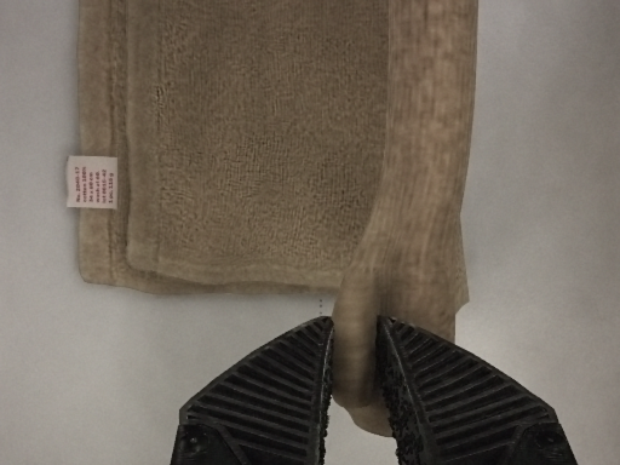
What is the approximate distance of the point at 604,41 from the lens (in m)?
0.395

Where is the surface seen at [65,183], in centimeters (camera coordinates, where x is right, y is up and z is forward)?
(-13.3, 2.7, 38.7)

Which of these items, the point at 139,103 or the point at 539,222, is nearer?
the point at 139,103

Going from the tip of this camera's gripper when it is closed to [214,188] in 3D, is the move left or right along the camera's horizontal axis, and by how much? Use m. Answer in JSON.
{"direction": "left", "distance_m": 0.062}

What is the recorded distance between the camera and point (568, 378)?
1.342 ft

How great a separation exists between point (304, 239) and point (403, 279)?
203 millimetres

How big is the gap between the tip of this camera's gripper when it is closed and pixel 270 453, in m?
0.057

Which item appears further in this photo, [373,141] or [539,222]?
[539,222]

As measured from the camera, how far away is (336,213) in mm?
373

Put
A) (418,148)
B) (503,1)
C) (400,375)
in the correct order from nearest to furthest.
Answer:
(400,375) → (418,148) → (503,1)

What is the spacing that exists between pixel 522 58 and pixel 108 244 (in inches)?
9.81

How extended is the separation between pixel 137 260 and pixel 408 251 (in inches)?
9.33

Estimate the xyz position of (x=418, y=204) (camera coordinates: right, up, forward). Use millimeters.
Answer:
(27, 7, 176)

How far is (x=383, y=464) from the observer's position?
408mm

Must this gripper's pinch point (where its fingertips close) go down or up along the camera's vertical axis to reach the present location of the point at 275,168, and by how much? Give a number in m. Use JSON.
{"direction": "up", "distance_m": 0.059}

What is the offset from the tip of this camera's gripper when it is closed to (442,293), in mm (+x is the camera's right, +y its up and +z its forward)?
(22, 10, 3)

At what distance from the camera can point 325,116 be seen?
0.368 m

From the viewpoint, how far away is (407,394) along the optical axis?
0.468 feet

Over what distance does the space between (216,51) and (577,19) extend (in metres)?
0.199

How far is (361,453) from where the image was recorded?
1.334 feet

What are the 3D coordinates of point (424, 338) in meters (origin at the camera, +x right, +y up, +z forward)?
(0.026, -0.024, 0.161)

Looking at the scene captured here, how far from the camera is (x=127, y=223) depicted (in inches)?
15.21

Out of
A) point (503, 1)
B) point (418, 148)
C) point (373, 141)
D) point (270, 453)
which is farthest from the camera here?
point (503, 1)

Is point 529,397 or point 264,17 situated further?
point 264,17

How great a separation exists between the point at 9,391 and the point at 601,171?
0.353m

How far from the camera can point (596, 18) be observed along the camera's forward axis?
0.394 meters

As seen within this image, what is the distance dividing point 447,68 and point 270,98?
0.210 metres
